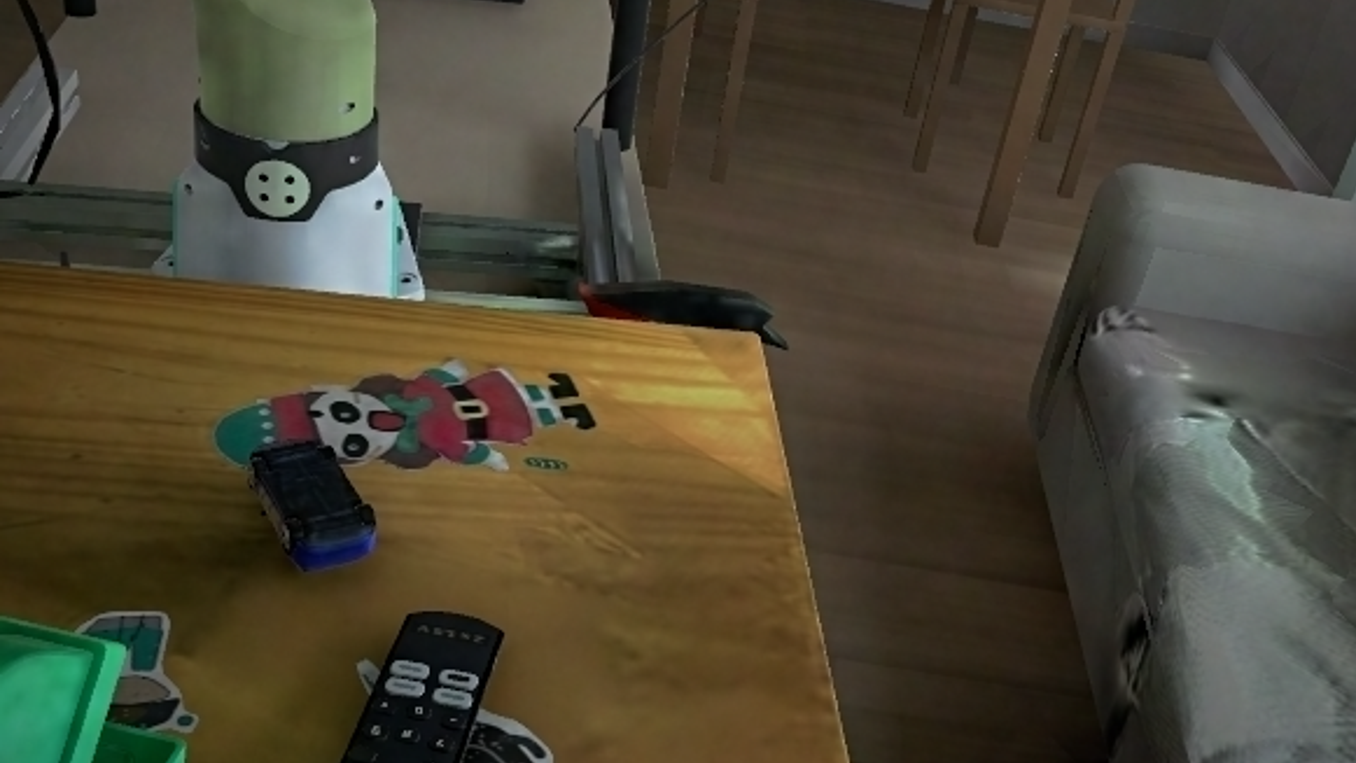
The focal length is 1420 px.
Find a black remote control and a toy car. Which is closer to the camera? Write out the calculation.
Black remote control: at (418, 726), depth: about 46.5 cm
Toy car: at (292, 488), depth: about 54.4 cm
Comparison: 46.5 < 54.4
Answer: black remote control
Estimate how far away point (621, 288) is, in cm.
107.4
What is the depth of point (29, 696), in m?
0.31
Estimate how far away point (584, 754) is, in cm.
48.7
